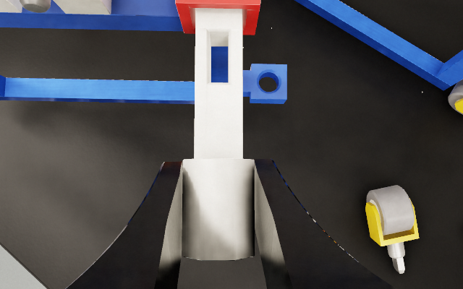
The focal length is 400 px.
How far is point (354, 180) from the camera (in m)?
0.380
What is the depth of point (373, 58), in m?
0.400
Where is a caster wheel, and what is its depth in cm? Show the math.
Location: (388, 223)
Endpoints: (386, 187), (401, 273)
Span in the image = sqrt((401 - 386)^2 + (273 - 187)^2) = 87 px
Physical span ≈ 7.9 cm
Distance = focal length * physical span / span in the image = 400 * 7.9 / 87 = 36.3 cm
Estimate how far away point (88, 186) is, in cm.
38.4
